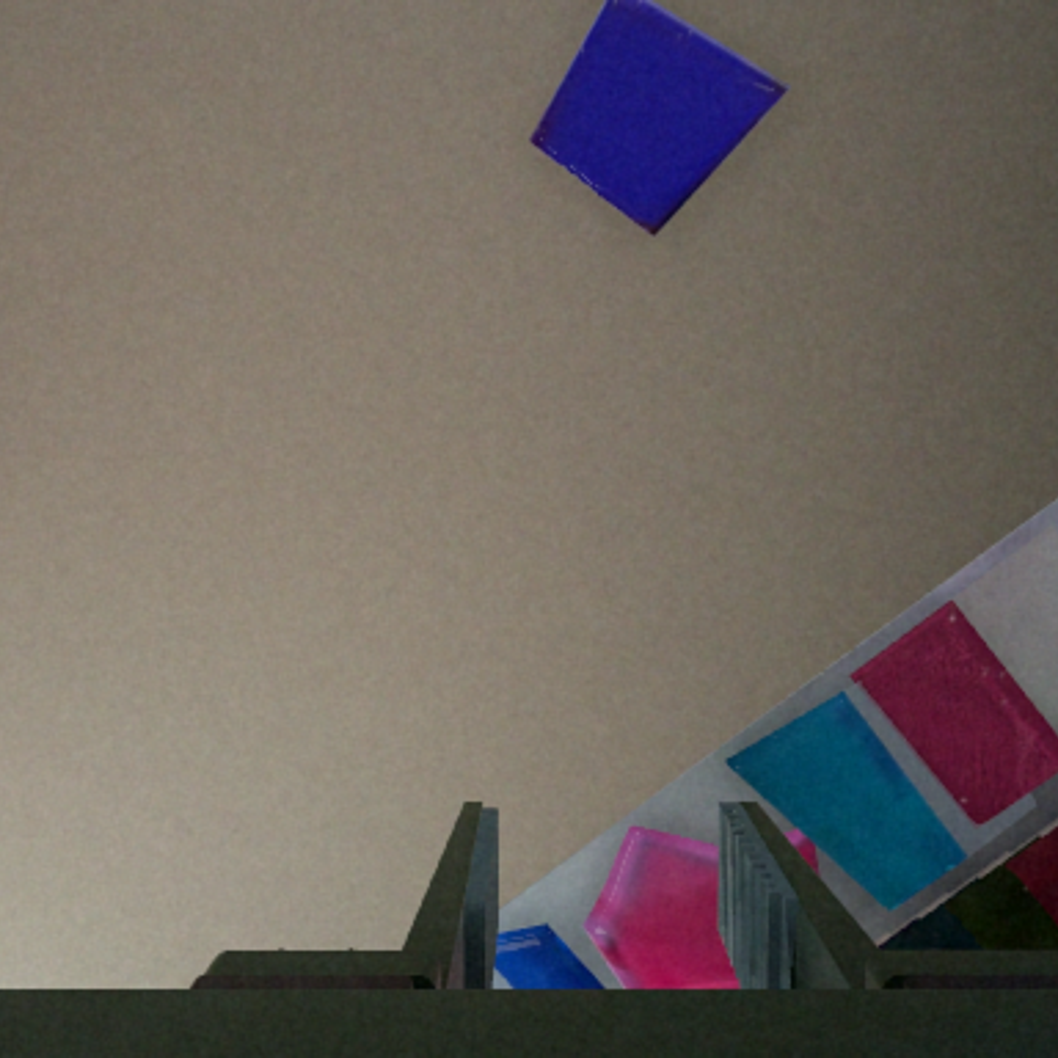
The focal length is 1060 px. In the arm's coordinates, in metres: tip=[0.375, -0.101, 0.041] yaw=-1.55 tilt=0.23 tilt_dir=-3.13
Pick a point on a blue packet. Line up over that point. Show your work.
Blue packet: at (673, 89)
Where the gripper would land: (590, 660)
Offset right in the image ≈ 0.018 m
Offset up in the image ≈ 0.146 m
Image right, in the arm's axes = (cos(yaw), sin(yaw)) = (cos(-1.55), sin(-1.55)) = (0.021, -1.000)
Image up, in the arm's axes = (-sin(yaw), cos(yaw)) = (1.000, 0.021)
Move = offset right × image right + offset up × image up = 0.018 × (0.021, -1.000) + 0.146 × (1.000, 0.021) = (0.146, -0.015) m
Target = tip + move = (0.375, -0.101) + (0.146, -0.015) = (0.521, -0.116) m
Distance to move = √(0.146² + (-0.015)²) = 0.147 m
Lined up before the move (within 0.02 m)? 0.147 ≥ 0.02, so no
